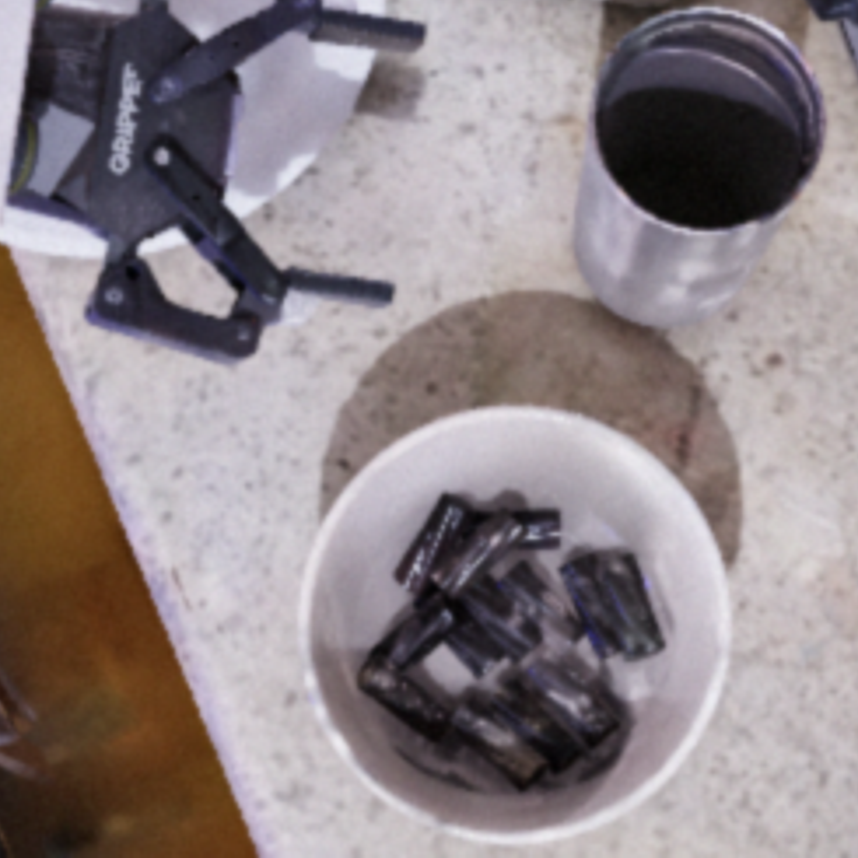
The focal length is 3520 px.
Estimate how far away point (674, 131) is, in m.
1.333
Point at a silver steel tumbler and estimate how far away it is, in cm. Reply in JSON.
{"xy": [698, 187], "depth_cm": 136.4}
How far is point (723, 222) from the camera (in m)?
1.361
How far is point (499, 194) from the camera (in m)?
1.375
